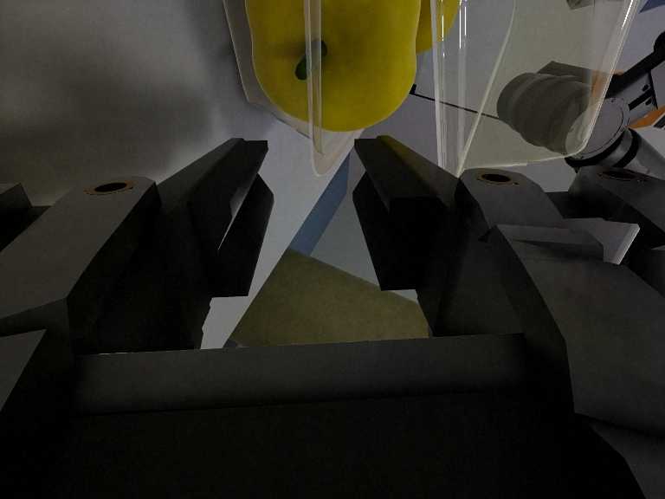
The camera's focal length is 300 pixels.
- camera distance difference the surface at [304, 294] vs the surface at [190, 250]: 31.2cm
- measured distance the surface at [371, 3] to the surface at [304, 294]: 30.4cm
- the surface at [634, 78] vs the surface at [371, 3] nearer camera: the surface at [371, 3]
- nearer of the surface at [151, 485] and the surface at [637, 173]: the surface at [151, 485]
